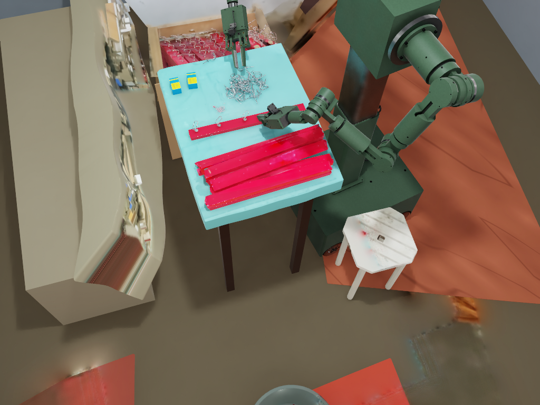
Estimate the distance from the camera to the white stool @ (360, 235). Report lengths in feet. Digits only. 8.3
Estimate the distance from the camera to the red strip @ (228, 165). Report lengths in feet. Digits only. 6.5
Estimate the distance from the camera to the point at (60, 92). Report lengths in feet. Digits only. 9.1
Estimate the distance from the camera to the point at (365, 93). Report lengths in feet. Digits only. 7.0
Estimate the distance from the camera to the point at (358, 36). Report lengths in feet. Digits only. 6.3
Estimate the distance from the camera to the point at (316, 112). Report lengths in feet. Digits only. 5.9
